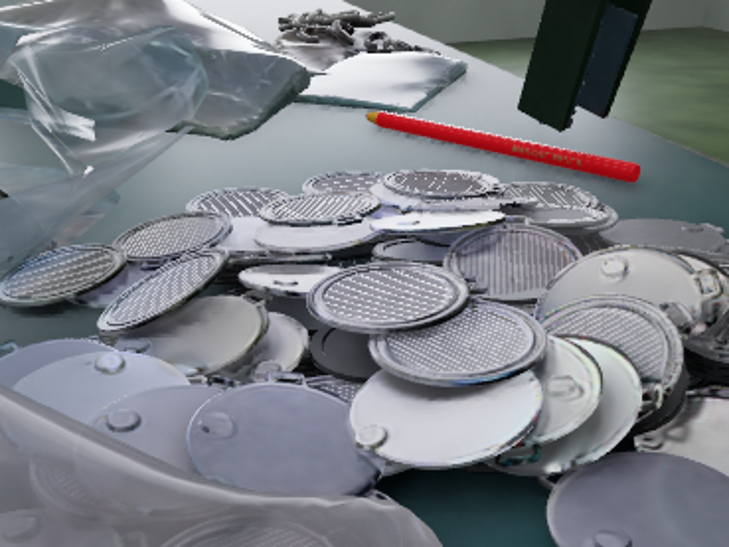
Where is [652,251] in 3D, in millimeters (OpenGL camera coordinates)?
(74, 6, -228)

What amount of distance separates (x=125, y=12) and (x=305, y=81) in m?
0.114

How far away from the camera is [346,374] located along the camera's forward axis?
0.722ft

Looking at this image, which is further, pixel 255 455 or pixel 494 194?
pixel 494 194

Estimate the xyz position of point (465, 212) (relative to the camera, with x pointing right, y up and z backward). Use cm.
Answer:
(3.3, 2.0, -28.9)

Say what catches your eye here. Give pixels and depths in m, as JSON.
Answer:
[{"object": "grey metal disc", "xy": [645, 504], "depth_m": 0.175}]

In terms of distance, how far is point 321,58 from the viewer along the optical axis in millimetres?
621

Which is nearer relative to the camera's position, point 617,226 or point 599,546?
point 599,546

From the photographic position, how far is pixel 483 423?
18.5cm

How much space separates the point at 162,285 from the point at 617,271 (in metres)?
0.127

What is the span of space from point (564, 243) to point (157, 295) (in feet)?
0.391

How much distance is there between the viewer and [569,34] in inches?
14.20

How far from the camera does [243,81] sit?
511 mm

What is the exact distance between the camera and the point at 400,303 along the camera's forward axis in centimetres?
22.3

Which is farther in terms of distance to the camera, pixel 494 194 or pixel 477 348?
pixel 494 194

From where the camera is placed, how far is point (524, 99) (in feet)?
1.268

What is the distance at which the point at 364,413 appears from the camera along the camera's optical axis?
19.5 centimetres
